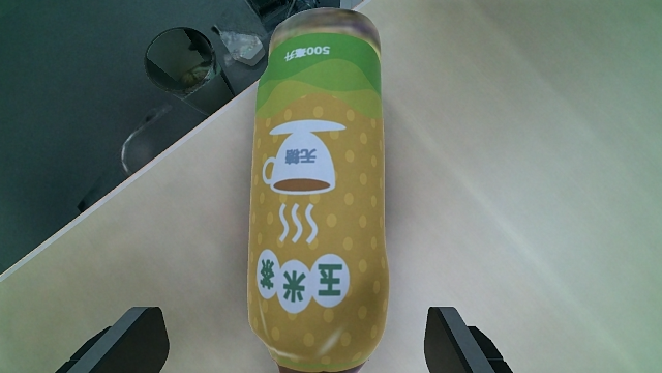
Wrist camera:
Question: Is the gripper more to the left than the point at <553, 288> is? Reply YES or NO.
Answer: YES.

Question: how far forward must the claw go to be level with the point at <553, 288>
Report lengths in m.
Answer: The remaining forward travel before the fingers are even with the point at <553, 288> is 0.063 m.

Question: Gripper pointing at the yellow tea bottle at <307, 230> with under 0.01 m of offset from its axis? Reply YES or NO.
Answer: NO.

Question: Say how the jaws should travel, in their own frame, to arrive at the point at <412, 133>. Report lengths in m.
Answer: The TCP reaches the point at <412, 133> after a tool-frame translation of 0.065 m right, 0.051 m up and 0.103 m forward.

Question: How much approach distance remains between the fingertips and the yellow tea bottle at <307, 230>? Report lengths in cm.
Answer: The along-axis distance from the fingertips to the yellow tea bottle at <307, 230> works out to 2.1 cm.

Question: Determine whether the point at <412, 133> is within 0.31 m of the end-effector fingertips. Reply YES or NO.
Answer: YES.

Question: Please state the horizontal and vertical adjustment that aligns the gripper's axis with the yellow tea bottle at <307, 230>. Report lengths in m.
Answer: The sideways and vertical offset from the gripper's axis to the yellow tea bottle at <307, 230> is 0.002 m right and 0.022 m up.

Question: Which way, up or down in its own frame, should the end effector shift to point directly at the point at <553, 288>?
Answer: In gripper coordinates, the vertical direction toward the point at <553, 288> is down.

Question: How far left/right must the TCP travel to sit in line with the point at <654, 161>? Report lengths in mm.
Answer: To line the gripper up with the point at <654, 161>, it needs to move 224 mm right.

